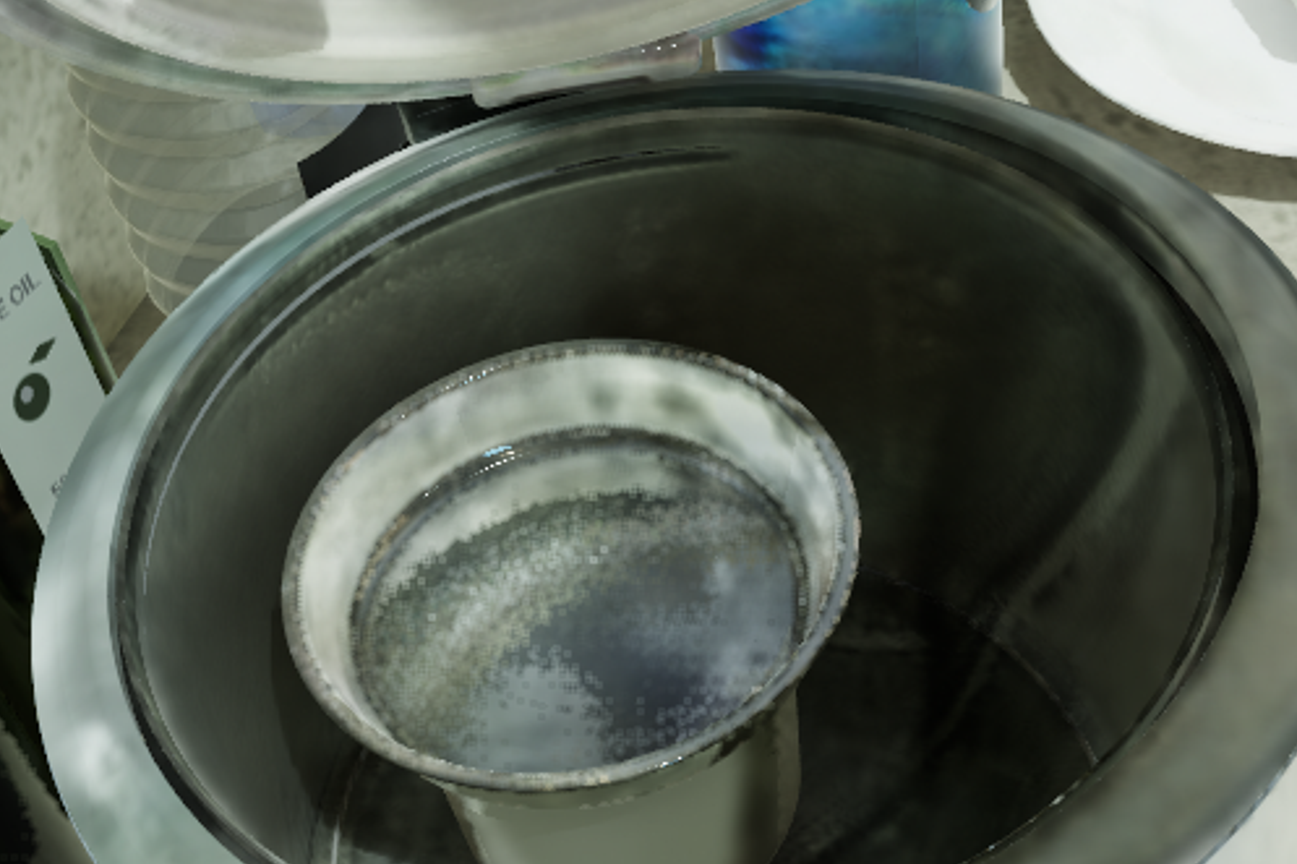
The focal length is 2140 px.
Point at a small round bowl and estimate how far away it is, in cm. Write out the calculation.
Pixel: (531, 627)
Edge pixels: (281, 574), (855, 574)
Size in the image = 855 - 281 = 574 px
True size ≈ 13.4 cm
Depth = focal length · true size / size in the image = 2140 · 13.4 / 574 = 50.0 cm
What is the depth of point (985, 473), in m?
0.552
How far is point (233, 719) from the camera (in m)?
0.527
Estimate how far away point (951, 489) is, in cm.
56.7
